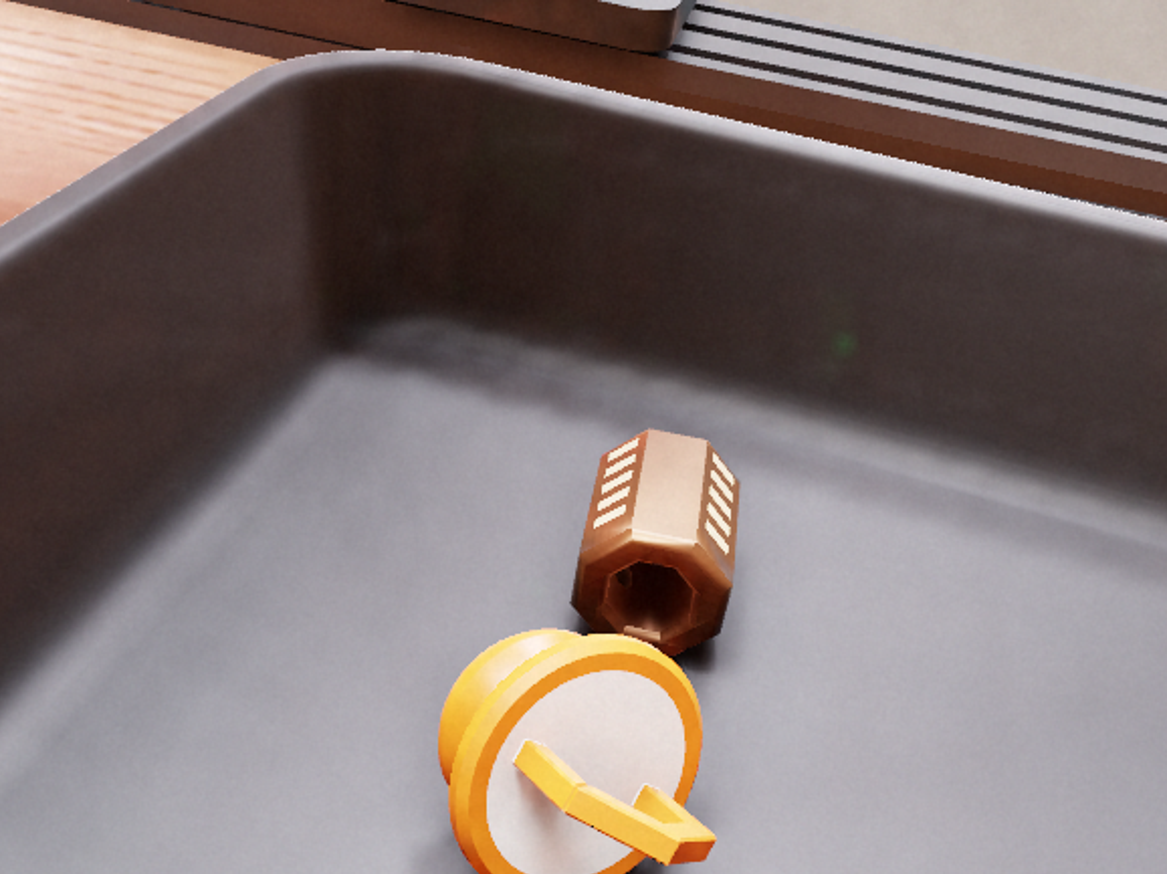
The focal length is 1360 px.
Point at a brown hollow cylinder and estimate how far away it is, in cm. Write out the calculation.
Location: (653, 487)
Opposite edges: (585, 526), (734, 559)
Span in pixels = √((734 − 585)² + (559 − 526)²) = 153 px
True span ≈ 2.0 cm
Distance from the camera = focal length × true span ÷ span in pixels = 1360 × 2.0 ÷ 153 = 17.8 cm
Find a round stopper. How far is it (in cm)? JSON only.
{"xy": [558, 725], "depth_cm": 13.9}
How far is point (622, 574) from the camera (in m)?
0.18
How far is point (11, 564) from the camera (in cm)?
16.1
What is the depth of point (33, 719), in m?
0.16
